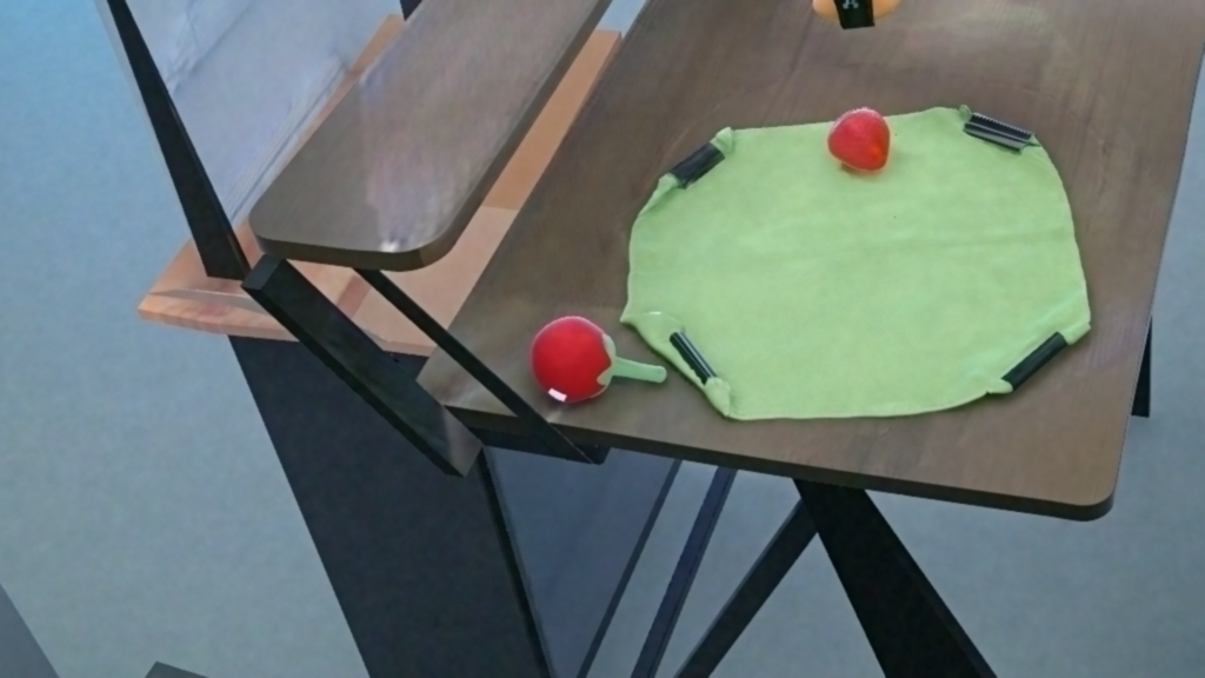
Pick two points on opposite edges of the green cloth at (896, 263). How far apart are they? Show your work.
Actual size: about 29.4 cm
Opposite edges: (627, 289), (1077, 246)
Size in the image = sqrt((1077 - 627)^2 + (289 - 246)^2) = 452 px
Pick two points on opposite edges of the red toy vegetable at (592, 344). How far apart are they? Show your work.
Actual size: about 4.5 cm
Opposite edges: (587, 320), (603, 390)
Size in the image = sqrt((603 - 587)^2 + (390 - 320)^2) = 72 px
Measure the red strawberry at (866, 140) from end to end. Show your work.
Actual size: about 4.2 cm
Opposite edges: (834, 124), (888, 151)
Size in the image = sqrt((888 - 834)^2 + (151 - 124)^2) = 60 px
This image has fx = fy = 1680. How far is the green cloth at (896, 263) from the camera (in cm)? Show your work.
Distance = focal length * actual size / size in the image = 1680 * 29.4 / 452 = 109.3 cm
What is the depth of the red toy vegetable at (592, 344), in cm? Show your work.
Distance = focal length * actual size / size in the image = 1680 * 4.5 / 72 = 105.0 cm
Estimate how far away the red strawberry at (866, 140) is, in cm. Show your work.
Distance = focal length * actual size / size in the image = 1680 * 4.2 / 60 = 117.6 cm
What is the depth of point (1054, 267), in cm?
107.7
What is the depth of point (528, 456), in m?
1.533
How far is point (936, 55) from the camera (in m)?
1.272
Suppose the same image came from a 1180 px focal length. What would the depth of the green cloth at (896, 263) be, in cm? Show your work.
Distance = focal length * actual size / size in the image = 1180 * 29.4 / 452 = 76.8 cm
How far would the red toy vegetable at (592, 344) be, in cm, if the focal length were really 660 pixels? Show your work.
Distance = focal length * actual size / size in the image = 660 * 4.5 / 72 = 41.2 cm
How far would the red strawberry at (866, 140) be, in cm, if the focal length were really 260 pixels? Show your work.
Distance = focal length * actual size / size in the image = 260 * 4.2 / 60 = 18.2 cm
